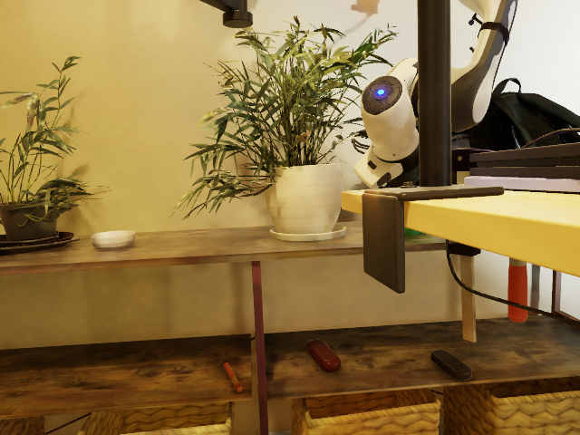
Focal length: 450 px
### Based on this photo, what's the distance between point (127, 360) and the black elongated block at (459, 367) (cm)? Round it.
78

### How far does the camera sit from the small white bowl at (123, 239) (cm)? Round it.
96

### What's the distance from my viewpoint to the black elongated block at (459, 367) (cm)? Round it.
99

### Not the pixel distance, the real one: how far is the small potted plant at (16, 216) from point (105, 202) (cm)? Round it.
24

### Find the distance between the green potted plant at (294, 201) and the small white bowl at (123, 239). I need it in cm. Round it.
37

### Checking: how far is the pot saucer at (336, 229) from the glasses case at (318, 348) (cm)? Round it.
29

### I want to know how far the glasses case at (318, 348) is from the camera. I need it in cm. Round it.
109

